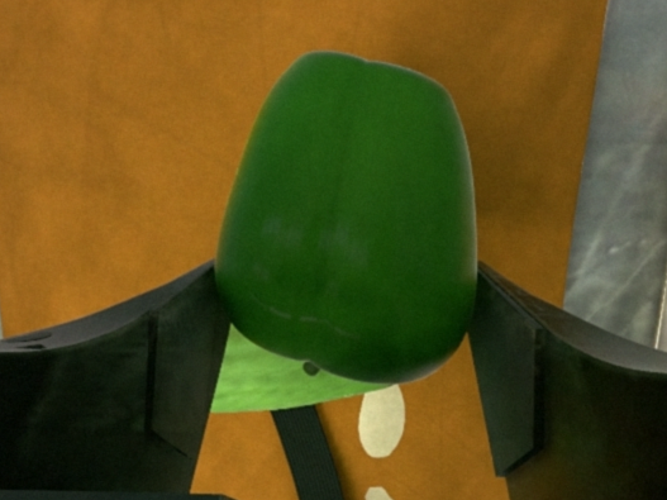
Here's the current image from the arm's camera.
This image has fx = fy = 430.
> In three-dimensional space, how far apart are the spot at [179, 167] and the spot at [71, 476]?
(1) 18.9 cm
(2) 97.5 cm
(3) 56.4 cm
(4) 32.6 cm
(1) 18.9 cm
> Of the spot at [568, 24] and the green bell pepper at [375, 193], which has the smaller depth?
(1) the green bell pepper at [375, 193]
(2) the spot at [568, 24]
(1) the green bell pepper at [375, 193]
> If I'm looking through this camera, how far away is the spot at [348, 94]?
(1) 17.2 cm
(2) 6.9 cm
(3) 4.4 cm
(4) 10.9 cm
(4) 10.9 cm
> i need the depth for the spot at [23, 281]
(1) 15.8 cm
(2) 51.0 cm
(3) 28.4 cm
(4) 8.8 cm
(3) 28.4 cm
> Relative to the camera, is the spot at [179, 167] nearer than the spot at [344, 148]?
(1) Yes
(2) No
(2) No
